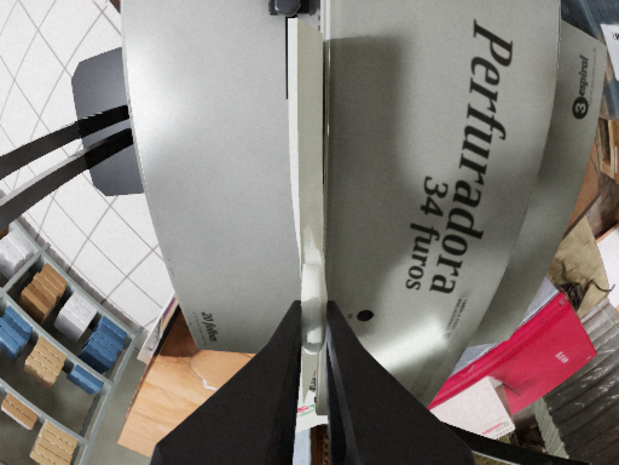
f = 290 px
I'd like to know the distance between the point at [449, 121] and the point at [466, 188]. In cm, please. Round it. approx. 4 cm
Estimate how far from the lens the point at [81, 16] is. In cm, please. Round it. approx. 83 cm
Tell me the distance between the point at [81, 16] and the point at [302, 93]. In cm, please. Round it. approx. 166 cm
Which sits closer to the camera, the point at [466, 188] or the point at [259, 143], in this frame? the point at [466, 188]
What's the distance to the point at [302, 93] from the camera position in cm? Round it. approx. 8 cm
If you stretched a string from the point at [400, 337] straight to the point at [259, 143], how long would it be in cm? Round it. approx. 19 cm
If I'm looking through this camera, how far away is the point at [400, 337] in cm? Round it. approx. 22 cm
